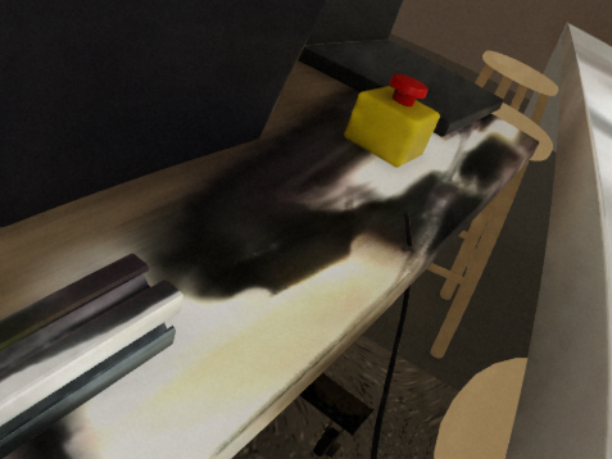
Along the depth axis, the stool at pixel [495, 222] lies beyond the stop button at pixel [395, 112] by 0.713 meters.
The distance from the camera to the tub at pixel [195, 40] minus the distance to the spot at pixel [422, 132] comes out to -0.216 meters.
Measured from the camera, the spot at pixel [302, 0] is 0.398 meters away.
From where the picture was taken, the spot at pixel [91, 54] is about 0.273 meters away.
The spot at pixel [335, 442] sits 1.055 meters from the camera.
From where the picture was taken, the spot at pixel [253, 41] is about 0.385 meters away.
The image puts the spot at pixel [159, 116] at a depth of 0.356 meters.
